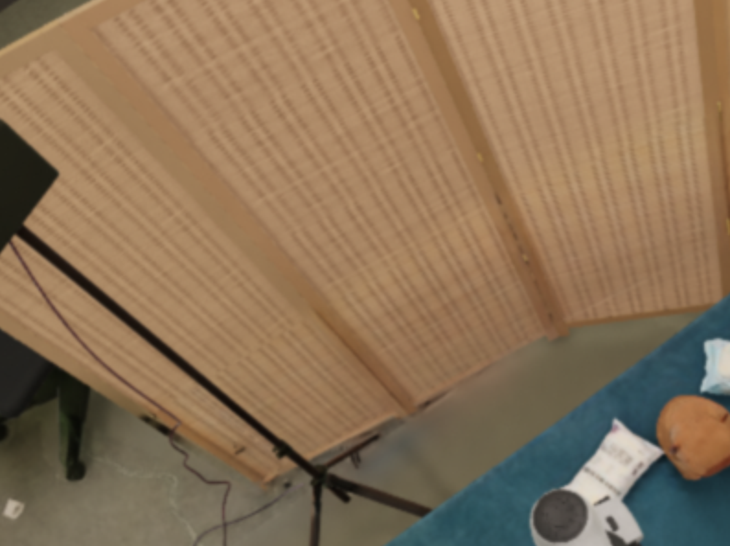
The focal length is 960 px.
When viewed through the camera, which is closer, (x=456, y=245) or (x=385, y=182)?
(x=385, y=182)

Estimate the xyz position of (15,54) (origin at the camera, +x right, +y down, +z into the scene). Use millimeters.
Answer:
(-546, -344, 1529)

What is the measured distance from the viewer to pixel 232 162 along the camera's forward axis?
1860 mm

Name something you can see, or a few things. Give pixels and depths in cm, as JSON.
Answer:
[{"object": "brown plush toy", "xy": [686, 418], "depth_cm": 165.2}]

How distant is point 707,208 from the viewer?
2.204 meters

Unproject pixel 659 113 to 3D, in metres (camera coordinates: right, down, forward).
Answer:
(0.605, -0.329, 1.914)

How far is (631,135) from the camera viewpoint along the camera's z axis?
1982mm

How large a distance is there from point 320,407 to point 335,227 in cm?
73.7

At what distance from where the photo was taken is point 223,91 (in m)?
1.717

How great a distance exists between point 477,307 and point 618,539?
1394 millimetres

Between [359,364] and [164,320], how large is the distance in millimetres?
610

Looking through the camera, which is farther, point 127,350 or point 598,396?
point 127,350

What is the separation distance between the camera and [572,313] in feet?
8.828

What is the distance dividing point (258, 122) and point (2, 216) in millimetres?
490

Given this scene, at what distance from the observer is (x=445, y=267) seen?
2.360m

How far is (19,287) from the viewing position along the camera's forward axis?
1.928 meters

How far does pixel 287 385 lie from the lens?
2.528 m

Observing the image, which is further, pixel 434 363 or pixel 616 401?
pixel 434 363
